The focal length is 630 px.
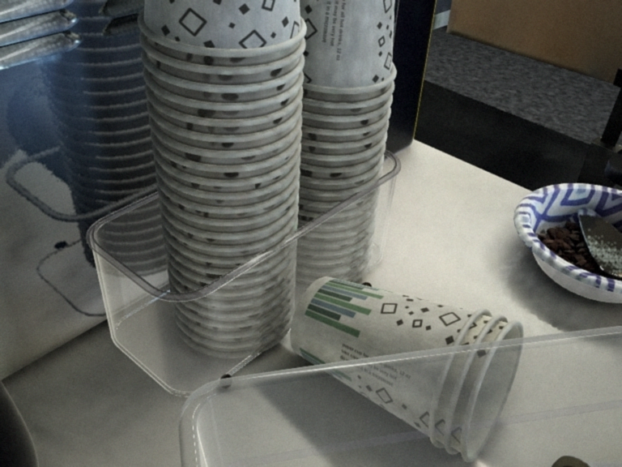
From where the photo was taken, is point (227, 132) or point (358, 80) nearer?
point (227, 132)

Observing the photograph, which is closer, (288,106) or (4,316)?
(288,106)

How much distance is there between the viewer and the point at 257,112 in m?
0.34

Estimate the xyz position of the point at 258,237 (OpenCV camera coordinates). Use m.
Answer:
(-0.032, 0.003, 0.390)

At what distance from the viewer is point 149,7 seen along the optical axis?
32.0cm

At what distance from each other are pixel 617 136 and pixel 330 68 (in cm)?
52.8

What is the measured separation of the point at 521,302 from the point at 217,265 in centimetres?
25.9

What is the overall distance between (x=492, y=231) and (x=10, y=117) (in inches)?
16.40

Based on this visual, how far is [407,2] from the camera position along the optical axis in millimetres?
580

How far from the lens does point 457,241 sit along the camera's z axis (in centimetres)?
57.4

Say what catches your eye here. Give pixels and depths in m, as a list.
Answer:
- clear cup holder (134, 254): 0.451 m

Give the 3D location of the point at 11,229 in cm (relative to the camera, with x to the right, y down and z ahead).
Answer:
(-17.7, -0.3, 37.5)

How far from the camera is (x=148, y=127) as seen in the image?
1.375ft

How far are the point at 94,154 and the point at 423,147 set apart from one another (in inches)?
16.19

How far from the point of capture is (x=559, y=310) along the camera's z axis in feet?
1.67

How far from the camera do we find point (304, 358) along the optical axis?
1.486 ft

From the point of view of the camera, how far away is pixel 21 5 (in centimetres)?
32.5

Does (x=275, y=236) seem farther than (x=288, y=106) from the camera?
Yes
